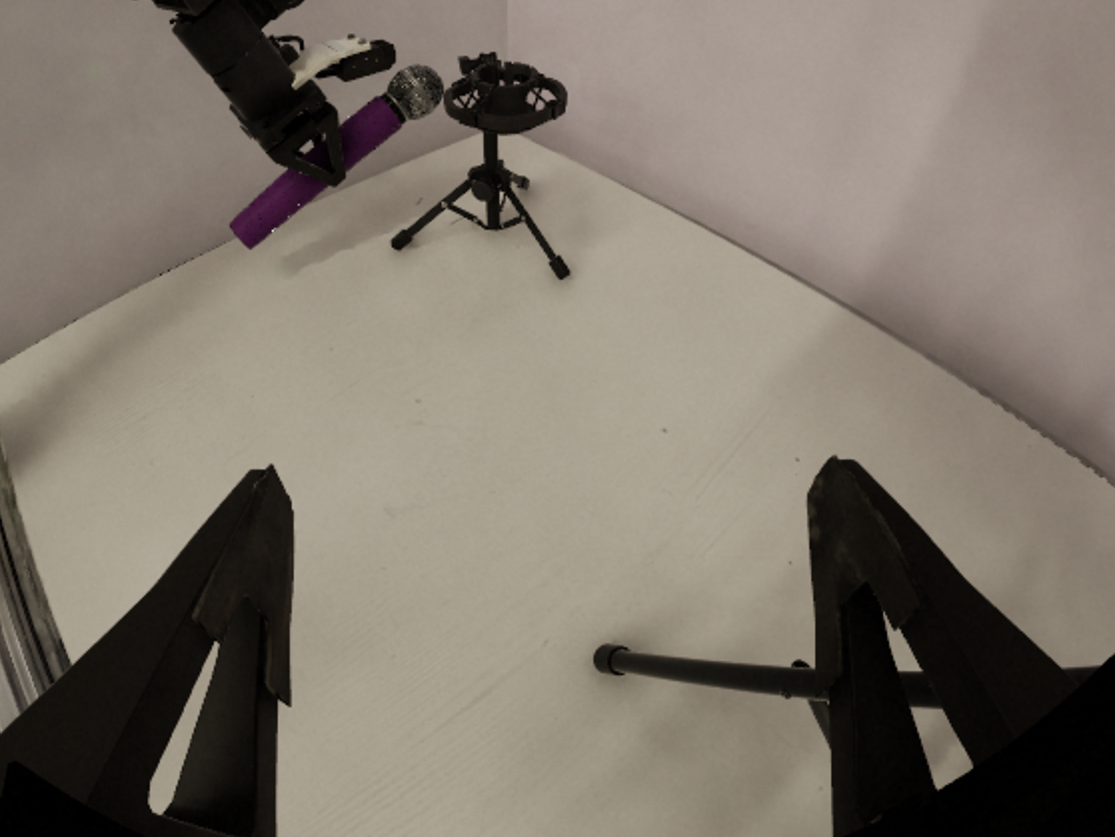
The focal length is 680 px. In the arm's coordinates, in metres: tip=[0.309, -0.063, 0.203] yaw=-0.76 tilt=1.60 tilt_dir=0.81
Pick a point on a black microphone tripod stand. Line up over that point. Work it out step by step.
Black microphone tripod stand: pixel (498, 100)
Spot straight below the gripper: (539, 793)
Offset right in the picture ≈ -0.032 m
Offset up in the picture ≈ 0.417 m
Picture right, in the arm's axes = (cos(yaw), sin(yaw)) = (cos(-0.76), sin(-0.76)) = (0.725, -0.689)
Picture up, in the arm's axes = (-sin(yaw), cos(yaw)) = (0.689, 0.725)
Move = offset right * picture right + offset up * picture up = -0.032 * (0.725, -0.689) + 0.417 * (0.689, 0.725) = (0.264, 0.324) m
New position = tip + move = (0.309, -0.063) + (0.264, 0.324) = (0.573, 0.261) m
Distance to move = sqrt(0.264^2 + 0.324^2) = 0.418 m
Already lined up (within 0.02 m)? 0.418 >= 0.02, so no
